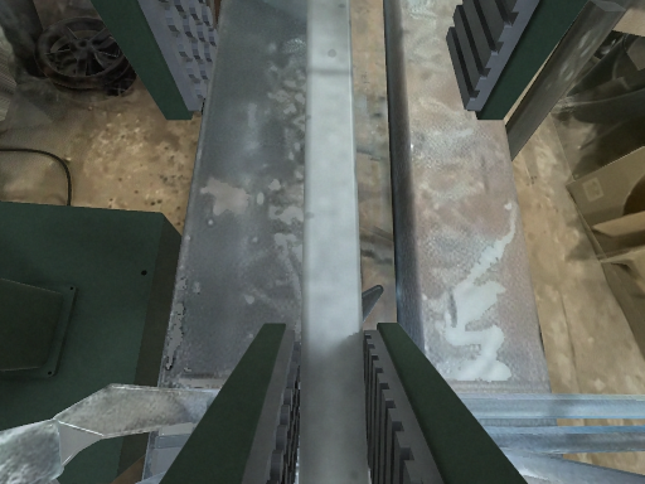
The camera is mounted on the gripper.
From the viewpoint of this photo, the grey metal bar at (339, 368) is 6.5 cm away.
From the viewpoint of this photo, the point at (306, 324) is 6.8 cm away.
From the viewpoint of this photo, the point at (24, 366) is 58.4 cm away.
From the viewpoint of this photo, the point at (447, 449) is 3.4 cm away.
From the viewpoint of this photo, the point at (311, 190) is 7.7 cm away.
From the viewpoint of this photo, the point at (583, 483) is 13.8 cm away.
The estimated depth of the point at (253, 432) from the camera is 3.6 cm.
